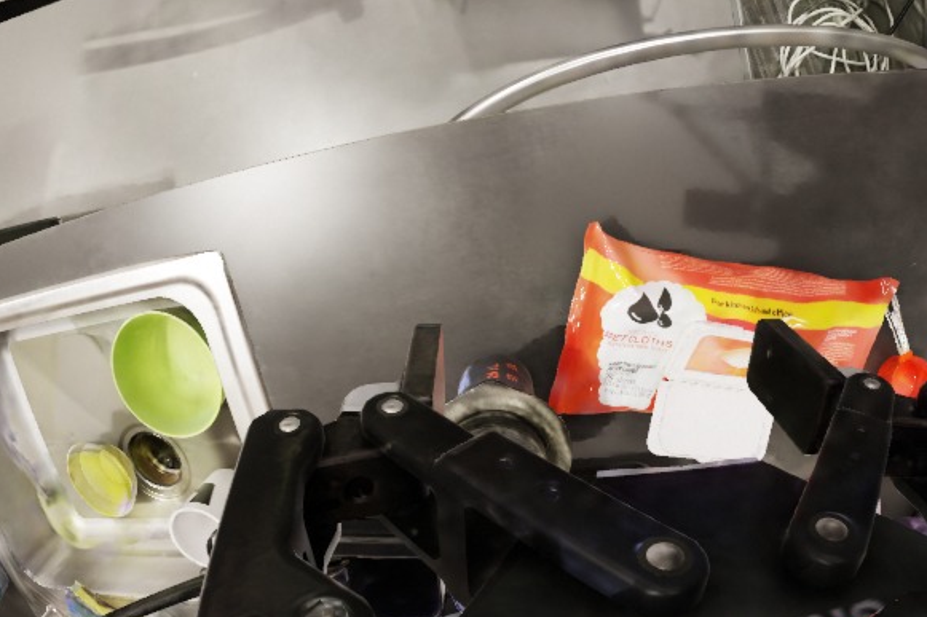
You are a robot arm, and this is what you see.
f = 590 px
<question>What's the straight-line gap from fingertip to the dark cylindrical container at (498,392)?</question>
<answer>221 mm.</answer>
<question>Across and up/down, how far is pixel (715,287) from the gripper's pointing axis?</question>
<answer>Right 147 mm / down 89 mm.</answer>
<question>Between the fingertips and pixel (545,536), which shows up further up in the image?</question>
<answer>The fingertips.</answer>
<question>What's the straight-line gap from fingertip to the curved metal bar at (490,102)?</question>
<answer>399 mm.</answer>
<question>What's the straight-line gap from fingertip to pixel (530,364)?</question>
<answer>337 mm.</answer>
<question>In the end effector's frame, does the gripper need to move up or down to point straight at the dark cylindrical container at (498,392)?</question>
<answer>Down.</answer>
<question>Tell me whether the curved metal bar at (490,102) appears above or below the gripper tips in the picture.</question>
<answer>Above.</answer>
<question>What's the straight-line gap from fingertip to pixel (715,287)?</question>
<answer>300 mm.</answer>
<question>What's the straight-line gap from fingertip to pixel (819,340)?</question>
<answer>347 mm.</answer>
